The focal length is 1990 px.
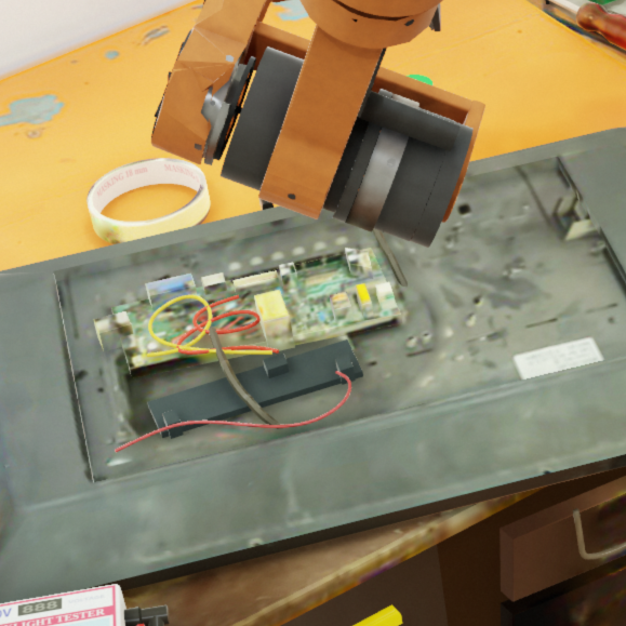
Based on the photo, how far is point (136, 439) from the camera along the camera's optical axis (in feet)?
3.95

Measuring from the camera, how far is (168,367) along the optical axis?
127.7 cm

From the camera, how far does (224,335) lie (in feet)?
4.23

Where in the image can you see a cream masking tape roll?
(131,231)

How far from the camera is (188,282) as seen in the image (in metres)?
1.32

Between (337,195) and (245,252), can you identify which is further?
(245,252)

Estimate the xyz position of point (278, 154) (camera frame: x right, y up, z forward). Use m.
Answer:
(-0.015, 0.071, 0.888)

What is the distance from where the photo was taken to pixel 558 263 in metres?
1.32

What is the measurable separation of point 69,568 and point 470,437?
0.25 meters

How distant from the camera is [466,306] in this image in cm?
129.2

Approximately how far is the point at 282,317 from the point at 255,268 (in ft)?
0.32

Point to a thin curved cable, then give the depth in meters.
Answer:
(261, 413), 1.224 meters

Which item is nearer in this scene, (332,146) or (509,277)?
(332,146)

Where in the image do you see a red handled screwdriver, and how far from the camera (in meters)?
(604,25), 1.586 meters

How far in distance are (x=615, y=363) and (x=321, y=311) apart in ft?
0.65

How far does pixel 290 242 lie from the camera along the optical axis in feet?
4.51

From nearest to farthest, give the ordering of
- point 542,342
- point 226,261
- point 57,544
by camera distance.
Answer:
point 57,544 < point 542,342 < point 226,261

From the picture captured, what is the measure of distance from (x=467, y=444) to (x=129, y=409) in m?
0.22

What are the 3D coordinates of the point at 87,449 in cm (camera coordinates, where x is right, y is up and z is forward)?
(-13.8, -8.3, 121.7)

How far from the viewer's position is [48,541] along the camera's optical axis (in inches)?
46.01
